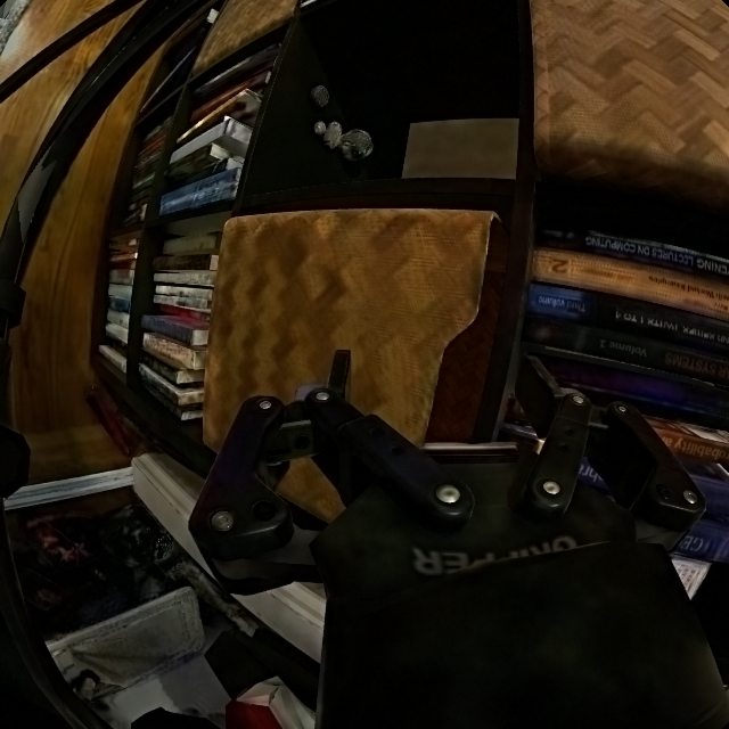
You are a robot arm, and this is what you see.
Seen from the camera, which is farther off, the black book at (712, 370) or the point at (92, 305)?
the point at (92, 305)
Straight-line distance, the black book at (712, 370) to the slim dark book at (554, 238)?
~16.8 centimeters
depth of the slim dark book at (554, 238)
~23.8 centimeters
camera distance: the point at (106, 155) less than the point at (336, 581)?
no
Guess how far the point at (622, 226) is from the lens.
~21.3 centimeters
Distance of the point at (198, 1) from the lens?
~3.1 centimeters
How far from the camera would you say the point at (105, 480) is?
~92.8 centimeters
